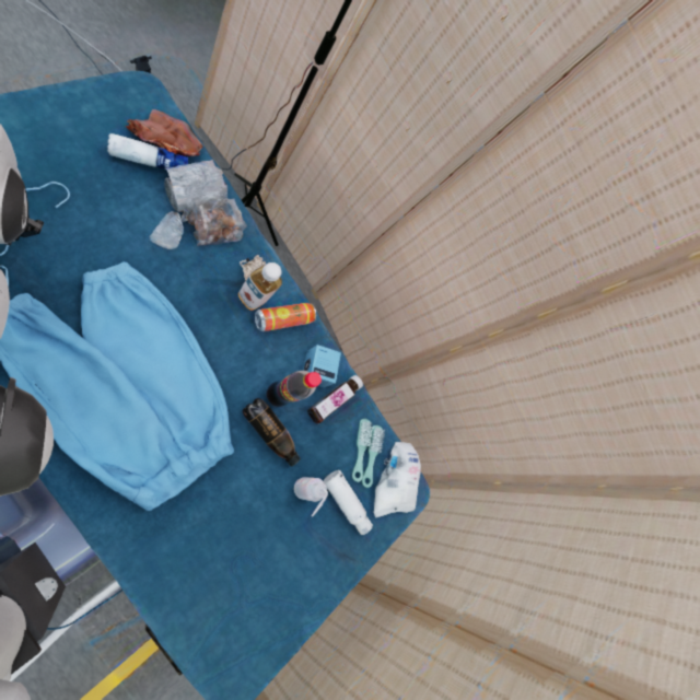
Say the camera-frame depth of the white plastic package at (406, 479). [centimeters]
~111.4 centimetres
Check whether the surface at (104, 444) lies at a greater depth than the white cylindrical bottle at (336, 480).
No
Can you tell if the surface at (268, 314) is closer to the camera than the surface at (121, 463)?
No
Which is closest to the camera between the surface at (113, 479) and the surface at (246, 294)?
The surface at (113, 479)
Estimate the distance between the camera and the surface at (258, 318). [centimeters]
~109.0 centimetres
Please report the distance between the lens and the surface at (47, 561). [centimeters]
~108.9 centimetres
